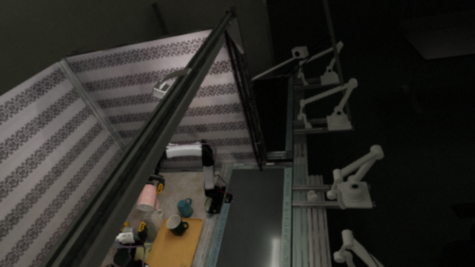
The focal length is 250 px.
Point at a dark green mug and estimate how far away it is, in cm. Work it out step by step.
Position in the image: (177, 228)
Endpoints: (169, 218), (184, 232)
Apparent span = sqrt((184 - 169)^2 + (232 - 218)^2) = 21 px
Actual span ≈ 11.9 cm
Distance from the camera = focal length * actual span / apparent span = 250 * 11.9 / 21 = 141.7 cm
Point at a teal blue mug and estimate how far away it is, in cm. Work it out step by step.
Position in the image: (187, 213)
Endpoints: (183, 199), (186, 218)
Apparent span = sqrt((186 - 183)^2 + (218 - 199)^2) = 19 px
Actual span ≈ 11.5 cm
Distance from the camera = focal length * actual span / apparent span = 250 * 11.5 / 19 = 151.3 cm
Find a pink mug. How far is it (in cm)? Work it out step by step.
Position in the image: (148, 189)
Endpoints: (145, 211), (152, 184)
Apparent span = sqrt((152 - 145)^2 + (211 - 184)^2) = 28 px
Actual span ≈ 13.1 cm
Distance from the camera = focal length * actual span / apparent span = 250 * 13.1 / 28 = 117.0 cm
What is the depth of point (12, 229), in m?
1.188
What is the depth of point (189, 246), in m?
1.385
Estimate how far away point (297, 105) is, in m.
2.189
